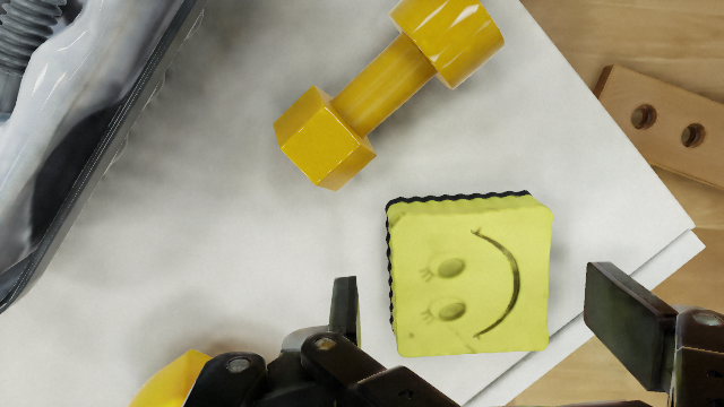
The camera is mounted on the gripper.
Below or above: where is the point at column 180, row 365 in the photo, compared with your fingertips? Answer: The point at column 180, row 365 appears below the fingertips in the photo.
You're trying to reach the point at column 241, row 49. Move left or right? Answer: Left, that's it.
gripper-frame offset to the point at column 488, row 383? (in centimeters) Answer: You'd move 1.4 cm right, 4.7 cm down and 1.2 cm forward.
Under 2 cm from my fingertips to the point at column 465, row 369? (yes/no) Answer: No.
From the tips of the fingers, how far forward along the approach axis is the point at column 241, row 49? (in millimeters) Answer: I'd say 16 mm.
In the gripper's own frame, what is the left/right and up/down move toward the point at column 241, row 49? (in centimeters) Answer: The in-plane displacement from the gripper axis to the point at column 241, row 49 amounts to 7.3 cm left and 7.6 cm up.
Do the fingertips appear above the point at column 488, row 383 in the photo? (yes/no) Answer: Yes.
